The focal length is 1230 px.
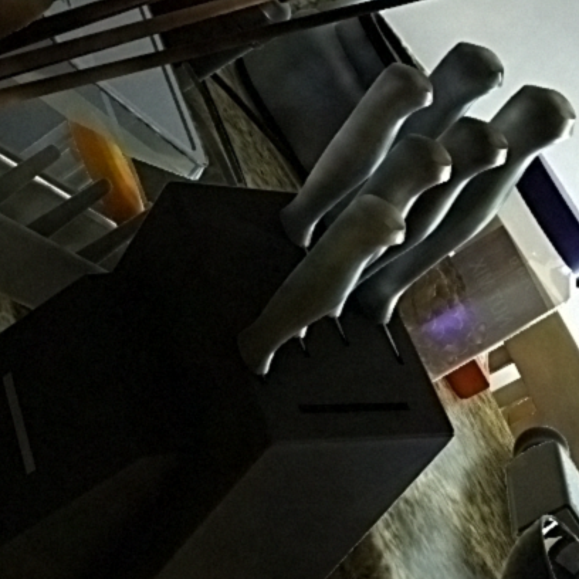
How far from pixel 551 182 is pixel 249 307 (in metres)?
0.41

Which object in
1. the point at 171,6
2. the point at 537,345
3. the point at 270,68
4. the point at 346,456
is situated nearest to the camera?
the point at 346,456

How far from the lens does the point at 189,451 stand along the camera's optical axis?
0.51 m

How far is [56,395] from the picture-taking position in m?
0.53

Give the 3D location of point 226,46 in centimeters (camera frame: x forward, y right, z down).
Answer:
(50.8, -2.6, -10.1)

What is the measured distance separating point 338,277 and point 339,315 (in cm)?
9.8

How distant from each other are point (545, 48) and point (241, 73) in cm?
52.2

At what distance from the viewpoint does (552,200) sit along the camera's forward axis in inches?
33.77

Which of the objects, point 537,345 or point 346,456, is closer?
point 346,456

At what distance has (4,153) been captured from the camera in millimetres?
585

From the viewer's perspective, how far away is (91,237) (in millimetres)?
664

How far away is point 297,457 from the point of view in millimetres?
486

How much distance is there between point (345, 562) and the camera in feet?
2.19

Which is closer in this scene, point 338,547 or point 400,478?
point 400,478

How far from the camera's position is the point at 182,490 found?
0.52m

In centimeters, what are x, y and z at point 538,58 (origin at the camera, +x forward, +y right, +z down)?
(137.3, 27.8, -25.8)

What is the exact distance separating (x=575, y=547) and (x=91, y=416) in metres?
0.44

